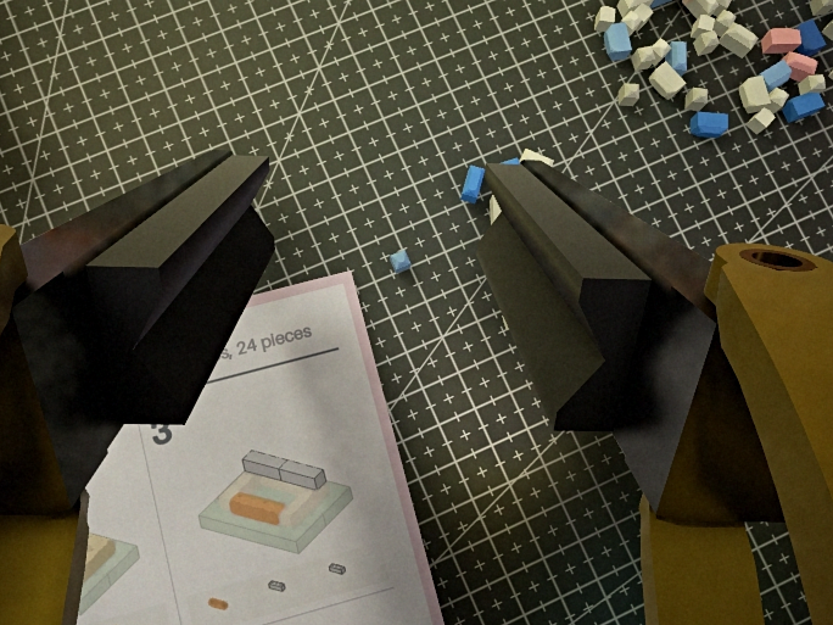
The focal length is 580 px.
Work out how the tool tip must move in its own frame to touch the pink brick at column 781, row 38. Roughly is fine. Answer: right 11 cm; up 3 cm; forward 5 cm
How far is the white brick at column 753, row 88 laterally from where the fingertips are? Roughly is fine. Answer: right 10 cm
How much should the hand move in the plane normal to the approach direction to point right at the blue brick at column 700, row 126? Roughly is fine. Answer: right 9 cm; up 1 cm
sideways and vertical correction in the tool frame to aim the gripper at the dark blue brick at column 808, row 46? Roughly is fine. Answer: right 12 cm; up 3 cm
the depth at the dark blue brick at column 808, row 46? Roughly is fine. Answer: around 16 cm
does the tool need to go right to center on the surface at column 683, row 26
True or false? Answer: true
